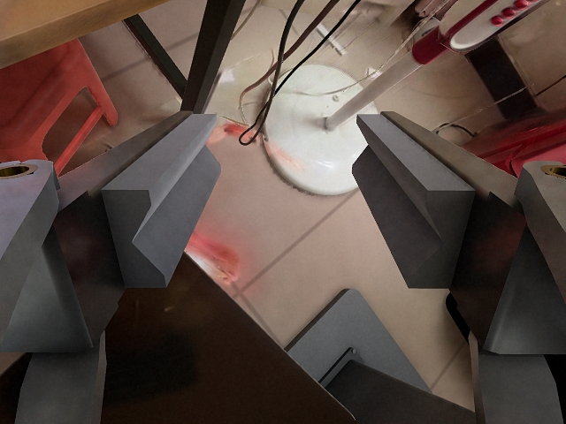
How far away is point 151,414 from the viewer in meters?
0.39

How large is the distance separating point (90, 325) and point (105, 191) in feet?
0.07

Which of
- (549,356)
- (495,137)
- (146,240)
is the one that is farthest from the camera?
(495,137)

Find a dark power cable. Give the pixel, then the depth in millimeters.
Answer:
(294, 14), 250 millimeters

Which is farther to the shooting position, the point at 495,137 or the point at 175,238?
the point at 495,137

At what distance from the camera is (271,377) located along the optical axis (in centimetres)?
44.8

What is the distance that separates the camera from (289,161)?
3.095 feet

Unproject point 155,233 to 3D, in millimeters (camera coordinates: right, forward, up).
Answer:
(-24, 67, -4)

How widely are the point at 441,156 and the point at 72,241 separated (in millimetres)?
64

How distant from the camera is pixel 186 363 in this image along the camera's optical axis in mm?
414

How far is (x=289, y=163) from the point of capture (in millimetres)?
943

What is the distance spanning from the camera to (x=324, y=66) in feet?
3.39

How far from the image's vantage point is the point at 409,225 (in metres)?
0.07

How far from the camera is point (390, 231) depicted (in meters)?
0.08

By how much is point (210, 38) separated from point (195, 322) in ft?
1.31

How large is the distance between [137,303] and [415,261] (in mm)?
402

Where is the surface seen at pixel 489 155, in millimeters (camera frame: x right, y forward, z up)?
(565, 966, 154)

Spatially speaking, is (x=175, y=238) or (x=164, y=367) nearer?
(x=175, y=238)
